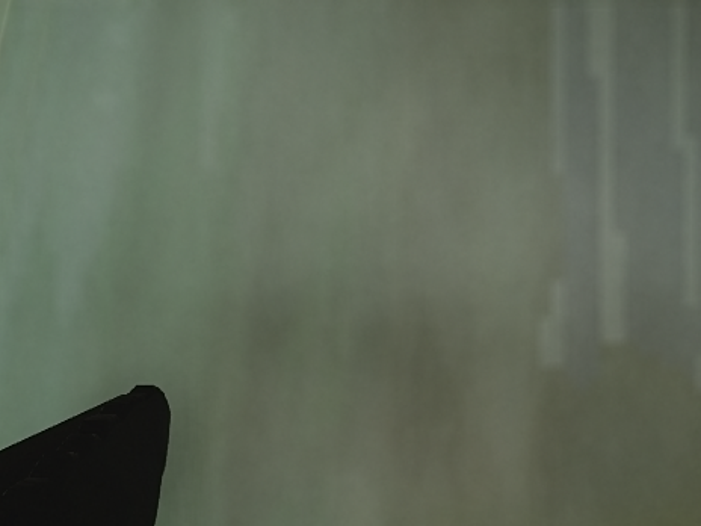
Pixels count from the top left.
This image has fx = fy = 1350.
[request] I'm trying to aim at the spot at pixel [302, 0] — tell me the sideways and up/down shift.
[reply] Left 0.041 metres, up 0.031 metres
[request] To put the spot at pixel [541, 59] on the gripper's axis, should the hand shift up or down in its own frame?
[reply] Up
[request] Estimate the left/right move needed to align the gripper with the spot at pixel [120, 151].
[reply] Left 0.062 metres
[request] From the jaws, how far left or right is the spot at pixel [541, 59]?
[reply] Left 0.014 metres
